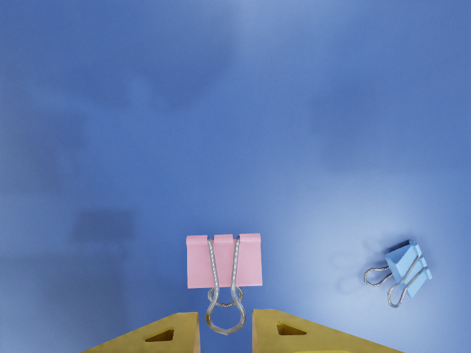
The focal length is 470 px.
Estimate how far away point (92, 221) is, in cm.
13.2
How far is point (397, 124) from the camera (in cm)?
12.2
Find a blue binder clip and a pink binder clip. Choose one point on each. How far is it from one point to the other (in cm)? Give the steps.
Blue binder clip: at (406, 271), depth ≈ 13.7 cm
Pink binder clip: at (233, 271), depth ≈ 9.0 cm
Difference across the image ≈ 5.1 cm
Depth difference = 13.7 − 9.0 = 4.7 cm
Straight-line distance = √(difference across the image² + depth difference²) = √(5.1² + 4.7²) = 6.9 cm
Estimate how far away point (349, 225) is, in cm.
13.6
